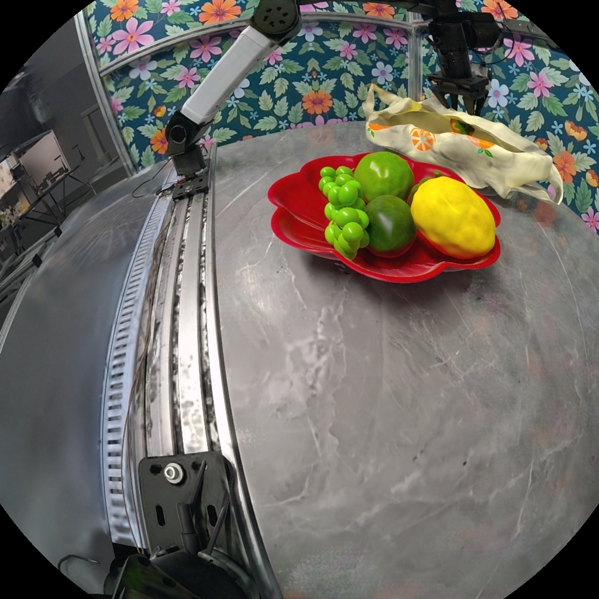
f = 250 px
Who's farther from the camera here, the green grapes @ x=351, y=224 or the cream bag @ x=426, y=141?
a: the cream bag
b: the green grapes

a

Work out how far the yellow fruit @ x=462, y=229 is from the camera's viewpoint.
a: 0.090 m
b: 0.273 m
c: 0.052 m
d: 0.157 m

d

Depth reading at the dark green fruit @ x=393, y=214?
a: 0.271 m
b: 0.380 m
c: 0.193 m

c

